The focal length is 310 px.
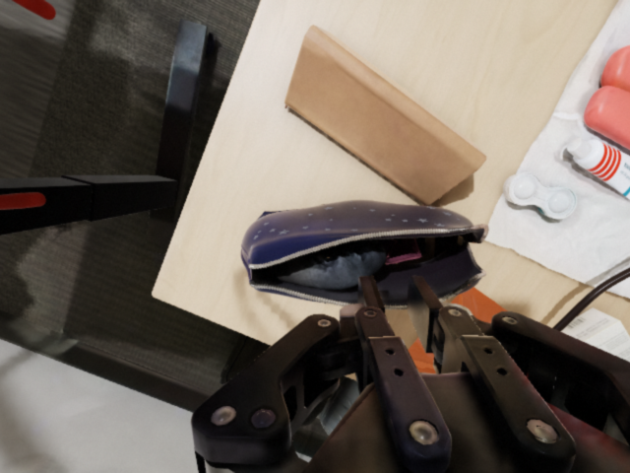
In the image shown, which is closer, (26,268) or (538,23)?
(538,23)

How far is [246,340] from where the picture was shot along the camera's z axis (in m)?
0.954

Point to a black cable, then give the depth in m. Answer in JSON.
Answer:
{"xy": [575, 310], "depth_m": 0.259}

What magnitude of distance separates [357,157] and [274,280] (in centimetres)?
13.9

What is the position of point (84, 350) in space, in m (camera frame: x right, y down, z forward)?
(-0.831, 0.412, 1.196)

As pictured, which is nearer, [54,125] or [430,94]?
[430,94]

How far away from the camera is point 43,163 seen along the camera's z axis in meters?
1.098

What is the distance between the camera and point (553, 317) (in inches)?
12.42

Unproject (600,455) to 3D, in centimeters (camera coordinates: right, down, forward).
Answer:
(6.2, 4.7, 6.4)

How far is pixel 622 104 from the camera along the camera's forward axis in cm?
25.5

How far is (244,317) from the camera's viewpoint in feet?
1.096

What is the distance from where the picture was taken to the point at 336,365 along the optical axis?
11.8 centimetres

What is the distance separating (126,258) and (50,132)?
46.4 centimetres

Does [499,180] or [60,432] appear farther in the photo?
[60,432]

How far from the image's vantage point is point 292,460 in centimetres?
7.5

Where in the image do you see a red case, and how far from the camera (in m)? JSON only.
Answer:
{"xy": [621, 69], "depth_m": 0.250}

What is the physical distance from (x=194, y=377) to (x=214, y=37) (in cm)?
117.8

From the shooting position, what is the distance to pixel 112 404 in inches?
41.27

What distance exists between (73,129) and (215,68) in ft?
1.660

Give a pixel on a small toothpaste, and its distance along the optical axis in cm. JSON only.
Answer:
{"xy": [598, 161], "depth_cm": 26.2}

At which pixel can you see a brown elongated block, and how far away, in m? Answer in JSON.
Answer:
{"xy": [344, 103], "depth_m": 0.248}
